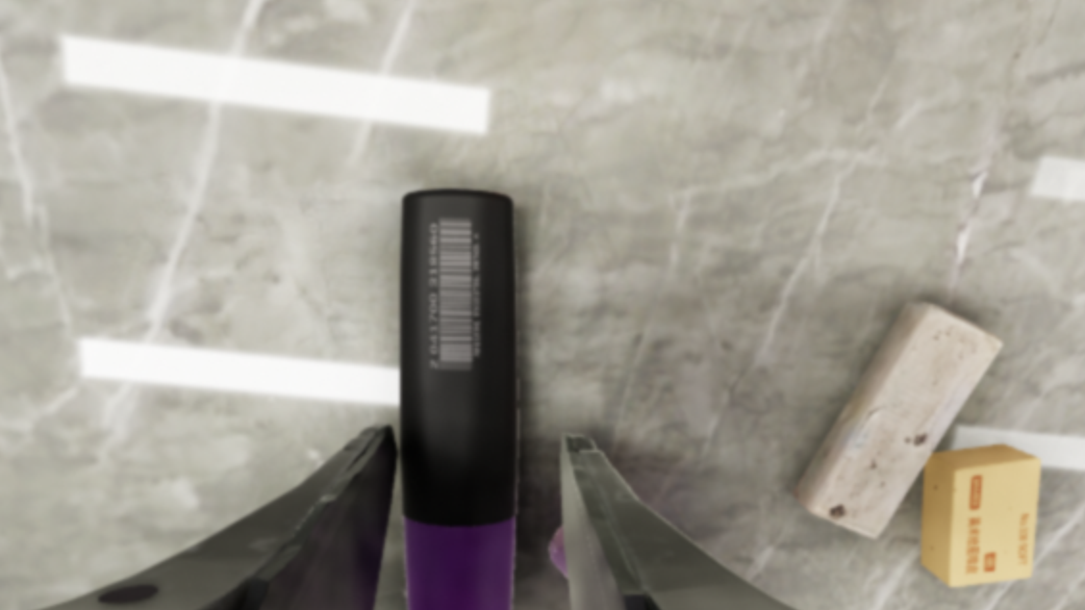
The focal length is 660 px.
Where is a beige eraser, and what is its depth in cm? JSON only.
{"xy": [932, 366], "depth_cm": 15.0}
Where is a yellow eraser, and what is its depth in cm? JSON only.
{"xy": [984, 497], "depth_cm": 15.8}
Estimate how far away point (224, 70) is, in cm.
13.9
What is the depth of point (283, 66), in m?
0.140
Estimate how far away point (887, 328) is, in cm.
15.9
